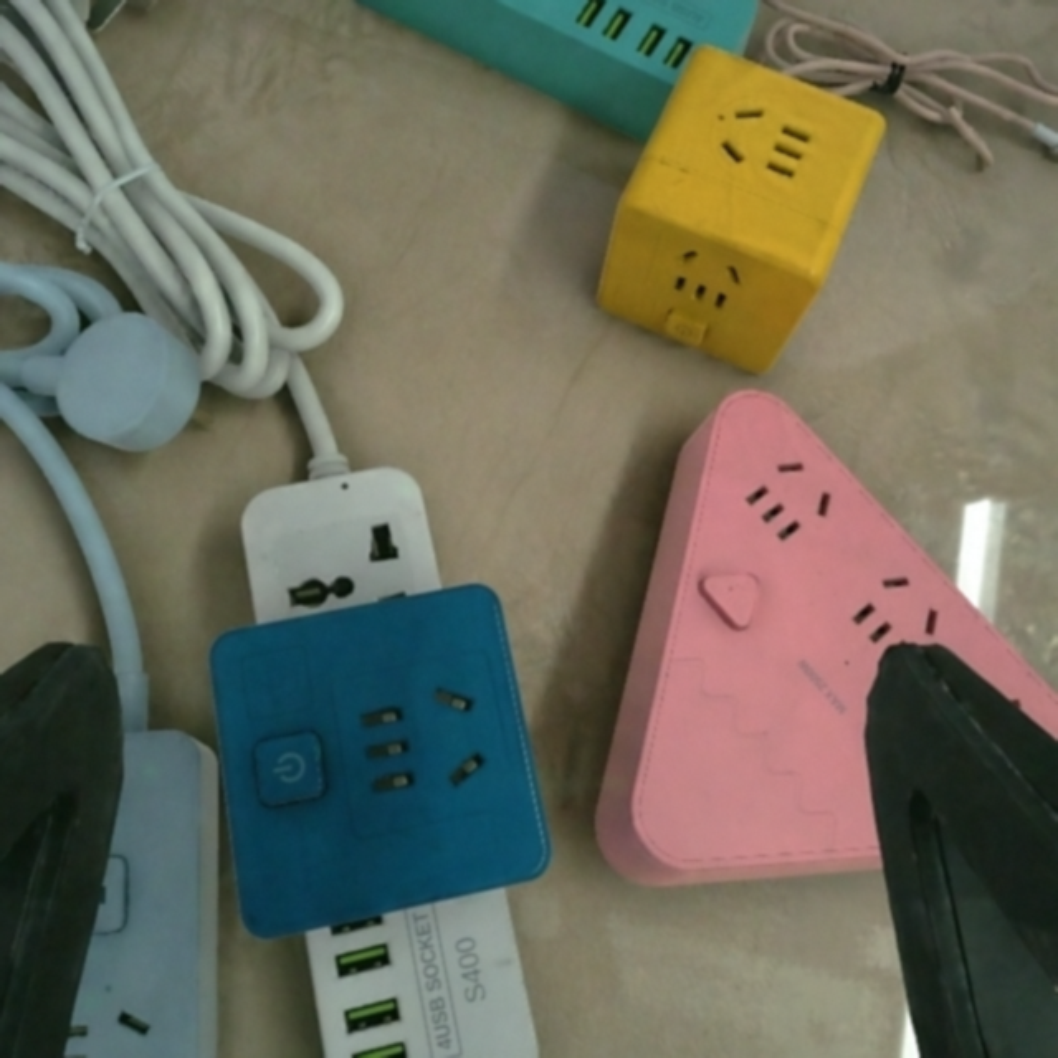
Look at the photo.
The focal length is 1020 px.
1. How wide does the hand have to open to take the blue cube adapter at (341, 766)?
about 2.3in
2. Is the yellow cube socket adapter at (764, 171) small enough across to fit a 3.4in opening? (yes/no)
yes
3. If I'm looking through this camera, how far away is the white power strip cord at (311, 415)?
about 11.9in
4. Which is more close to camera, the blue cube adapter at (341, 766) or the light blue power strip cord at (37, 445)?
the blue cube adapter
